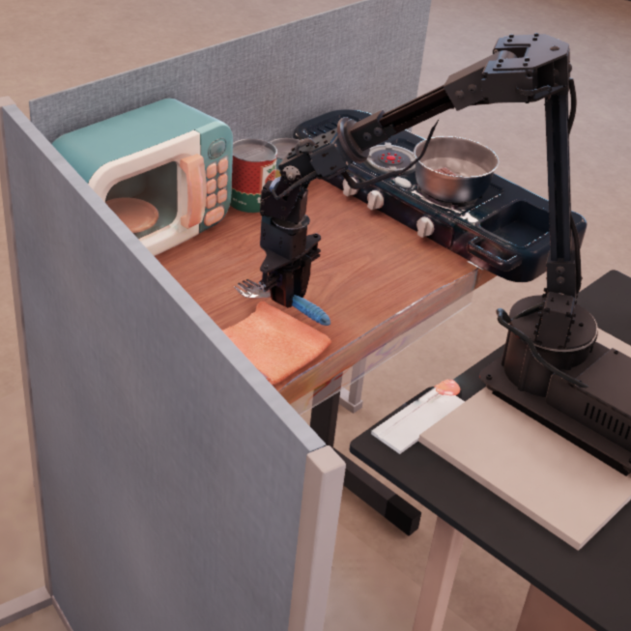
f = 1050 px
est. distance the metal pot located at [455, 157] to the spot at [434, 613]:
0.64 m
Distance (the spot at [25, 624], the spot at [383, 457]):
0.91 m
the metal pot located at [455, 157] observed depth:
1.48 m
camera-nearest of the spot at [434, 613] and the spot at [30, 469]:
The spot at [434, 613]
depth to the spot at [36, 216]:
1.23 m
